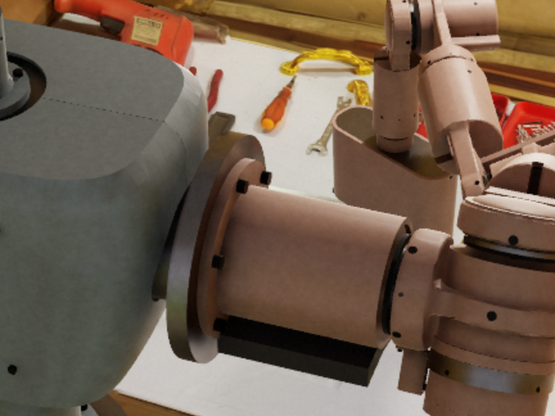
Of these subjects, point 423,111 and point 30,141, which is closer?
point 30,141

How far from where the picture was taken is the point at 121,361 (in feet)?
4.585

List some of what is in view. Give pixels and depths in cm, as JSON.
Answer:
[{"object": "yellow curved strip", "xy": [288, 71], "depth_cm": 240.3}, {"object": "red electric drill", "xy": [121, 19], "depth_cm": 242.0}]

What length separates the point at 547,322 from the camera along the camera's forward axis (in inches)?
50.82

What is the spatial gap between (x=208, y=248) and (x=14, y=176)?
0.140 metres

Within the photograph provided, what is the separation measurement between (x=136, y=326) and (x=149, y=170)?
0.446ft

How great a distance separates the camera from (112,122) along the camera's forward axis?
133.0 cm

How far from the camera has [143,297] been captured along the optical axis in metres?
1.358

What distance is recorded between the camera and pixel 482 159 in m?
1.698

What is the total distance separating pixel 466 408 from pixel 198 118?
276 millimetres

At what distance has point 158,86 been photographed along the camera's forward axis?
53.73 inches

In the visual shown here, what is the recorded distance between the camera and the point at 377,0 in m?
2.441

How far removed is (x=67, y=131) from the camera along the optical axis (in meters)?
1.323

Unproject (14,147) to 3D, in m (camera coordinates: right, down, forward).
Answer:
(-0.177, -0.041, 1.310)

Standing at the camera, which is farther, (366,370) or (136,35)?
(136,35)

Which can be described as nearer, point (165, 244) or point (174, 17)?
point (165, 244)

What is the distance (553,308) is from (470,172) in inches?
15.24

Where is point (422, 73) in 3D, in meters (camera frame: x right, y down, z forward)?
(0.135, -0.125, 1.807)
